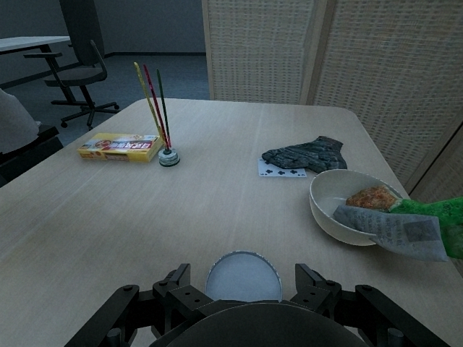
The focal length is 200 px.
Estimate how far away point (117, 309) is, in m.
0.096
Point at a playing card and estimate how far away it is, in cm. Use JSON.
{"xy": [275, 170], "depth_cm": 38.6}
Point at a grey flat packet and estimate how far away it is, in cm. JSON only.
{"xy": [392, 237], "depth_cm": 20.3}
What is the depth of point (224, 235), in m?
0.282
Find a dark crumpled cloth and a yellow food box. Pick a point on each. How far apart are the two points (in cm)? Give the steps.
Dark crumpled cloth: pixel (302, 154), depth ≈ 39.9 cm
Yellow food box: pixel (107, 146), depth ≈ 42.8 cm
Difference across the image ≈ 39.8 cm
Depth difference = 42.8 − 39.9 = 2.9 cm
Total distance = √(difference across the image² + depth difference²) = √(39.8² + 2.9²) = 39.9 cm
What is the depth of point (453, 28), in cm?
54.7
